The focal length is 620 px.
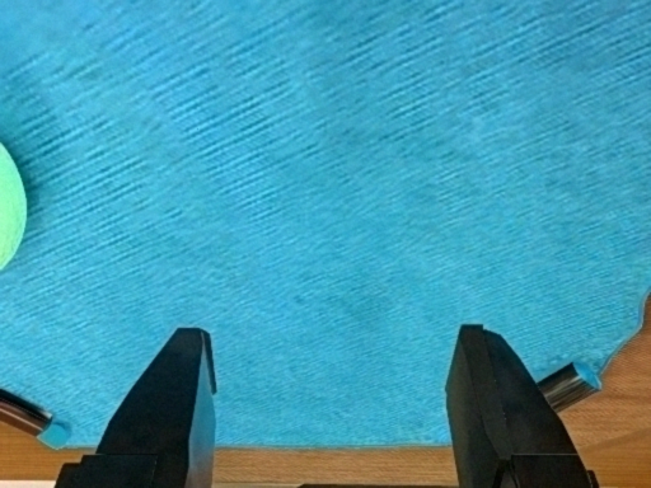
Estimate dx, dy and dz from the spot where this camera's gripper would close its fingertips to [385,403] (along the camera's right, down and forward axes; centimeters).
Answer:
(2.4, 4.1, 11.7)

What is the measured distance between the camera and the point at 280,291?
0.729 ft

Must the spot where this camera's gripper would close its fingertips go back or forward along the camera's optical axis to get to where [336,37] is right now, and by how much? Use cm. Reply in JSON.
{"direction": "forward", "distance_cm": 2.6}

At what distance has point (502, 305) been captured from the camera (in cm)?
22.5

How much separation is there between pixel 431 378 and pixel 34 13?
18.6 cm

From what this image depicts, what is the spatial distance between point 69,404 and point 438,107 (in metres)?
0.194

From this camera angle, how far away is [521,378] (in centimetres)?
11.8

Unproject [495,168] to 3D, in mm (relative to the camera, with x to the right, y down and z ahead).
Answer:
(52, -23, 191)

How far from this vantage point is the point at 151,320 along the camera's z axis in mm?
231

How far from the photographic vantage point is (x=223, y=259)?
214 mm

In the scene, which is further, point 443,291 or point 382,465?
point 382,465

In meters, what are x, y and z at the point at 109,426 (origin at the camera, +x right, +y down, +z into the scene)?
(-0.038, 0.032, 0.109)

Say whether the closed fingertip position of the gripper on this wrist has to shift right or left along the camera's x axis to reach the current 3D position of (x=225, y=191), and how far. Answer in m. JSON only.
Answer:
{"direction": "left", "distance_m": 0.033}

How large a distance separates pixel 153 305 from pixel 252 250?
0.150 feet

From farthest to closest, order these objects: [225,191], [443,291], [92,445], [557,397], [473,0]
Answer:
[92,445] > [557,397] > [443,291] > [225,191] > [473,0]

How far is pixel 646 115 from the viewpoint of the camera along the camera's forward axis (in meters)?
0.180

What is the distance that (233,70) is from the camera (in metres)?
0.174

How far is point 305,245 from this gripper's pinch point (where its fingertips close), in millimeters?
73

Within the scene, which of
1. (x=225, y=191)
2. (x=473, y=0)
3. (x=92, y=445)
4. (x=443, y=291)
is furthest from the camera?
(x=92, y=445)

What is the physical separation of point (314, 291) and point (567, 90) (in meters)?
0.105

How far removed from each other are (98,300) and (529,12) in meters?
0.171

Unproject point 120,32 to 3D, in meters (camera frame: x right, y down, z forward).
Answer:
(-0.055, -0.057, 0.168)

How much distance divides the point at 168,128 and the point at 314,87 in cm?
4.6

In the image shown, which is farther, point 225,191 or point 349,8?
point 225,191

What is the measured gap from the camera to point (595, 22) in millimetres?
165

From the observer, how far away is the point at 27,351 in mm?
242

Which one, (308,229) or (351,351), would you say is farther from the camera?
(351,351)
